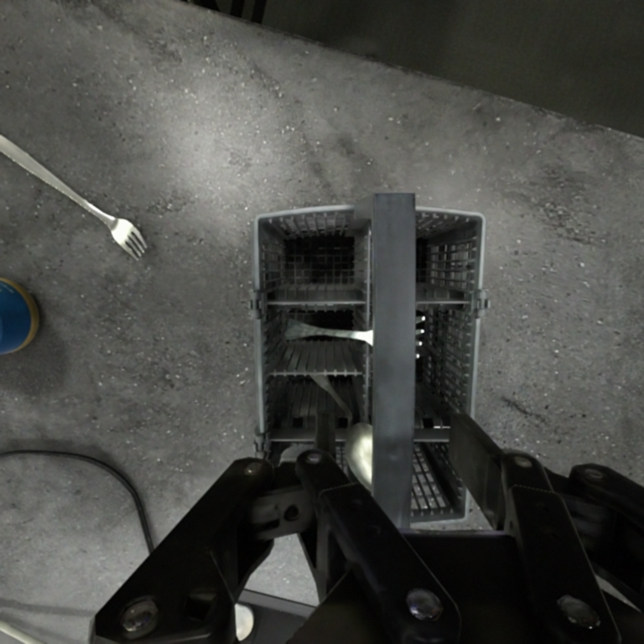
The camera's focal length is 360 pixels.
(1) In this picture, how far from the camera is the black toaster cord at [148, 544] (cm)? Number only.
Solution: 39.2
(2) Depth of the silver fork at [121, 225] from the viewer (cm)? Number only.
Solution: 34.6
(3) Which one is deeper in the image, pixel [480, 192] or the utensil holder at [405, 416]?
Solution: pixel [480, 192]
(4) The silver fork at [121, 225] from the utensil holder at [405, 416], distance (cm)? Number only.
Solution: 32.8
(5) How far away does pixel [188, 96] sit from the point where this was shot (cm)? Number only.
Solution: 33.2
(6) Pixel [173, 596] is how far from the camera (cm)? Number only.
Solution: 6.6
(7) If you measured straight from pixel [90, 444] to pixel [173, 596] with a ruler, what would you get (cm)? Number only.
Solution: 39.4
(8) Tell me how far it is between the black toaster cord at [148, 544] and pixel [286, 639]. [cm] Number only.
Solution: 20.4
